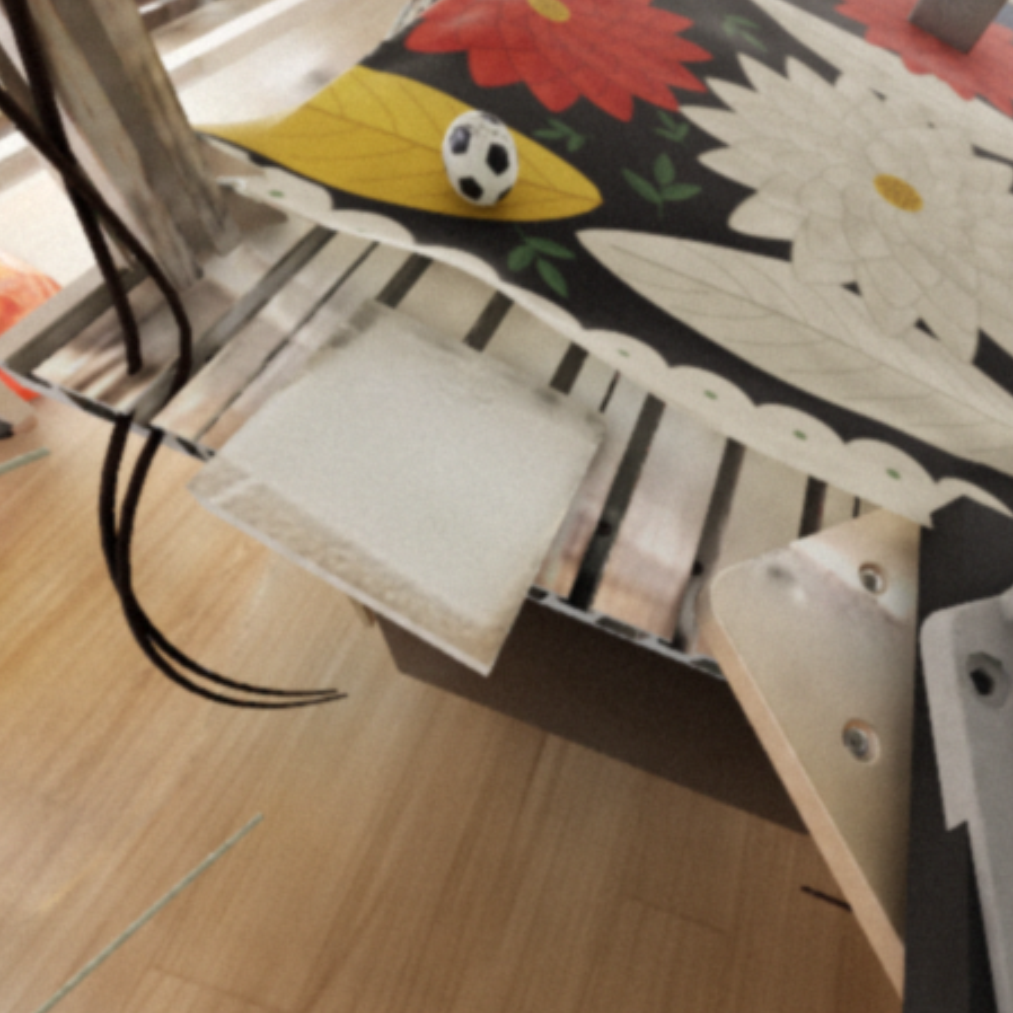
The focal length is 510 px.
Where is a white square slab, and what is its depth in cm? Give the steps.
Pixel: (438, 513)
Endpoints: (263, 404), (550, 547)
Apparent size = √((550 - 263)² + (547 - 404)²) = 321 px
True size ≈ 10.7 cm
Depth = focal length × true size / apparent size = 510 × 10.7 / 321 = 17.0 cm
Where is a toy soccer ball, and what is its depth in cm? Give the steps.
Pixel: (486, 161)
Endpoints: (442, 157), (518, 157)
Apparent size = 518 - 442 = 76 px
True size ≈ 3.4 cm
Depth = focal length × true size / apparent size = 510 × 3.4 / 76 = 22.8 cm
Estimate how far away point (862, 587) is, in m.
0.190
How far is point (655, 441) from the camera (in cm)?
21.5
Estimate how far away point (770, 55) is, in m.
0.390
